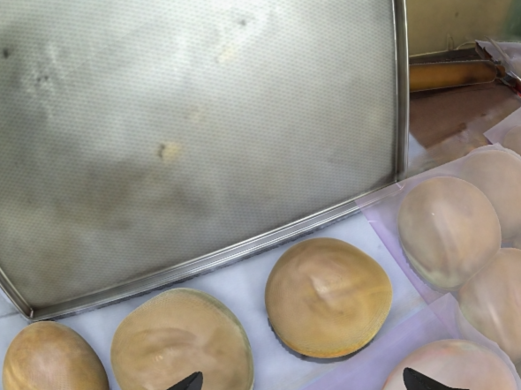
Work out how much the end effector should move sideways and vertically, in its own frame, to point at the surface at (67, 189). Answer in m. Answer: left by 0.185, then up by 0.078
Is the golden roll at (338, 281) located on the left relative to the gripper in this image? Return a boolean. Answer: false
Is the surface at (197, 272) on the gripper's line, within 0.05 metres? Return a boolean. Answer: false
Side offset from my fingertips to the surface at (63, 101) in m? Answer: left by 0.173
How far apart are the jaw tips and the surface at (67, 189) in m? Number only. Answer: 0.218
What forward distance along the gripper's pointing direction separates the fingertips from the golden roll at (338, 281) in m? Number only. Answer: 0.116
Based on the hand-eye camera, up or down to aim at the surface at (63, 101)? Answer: up
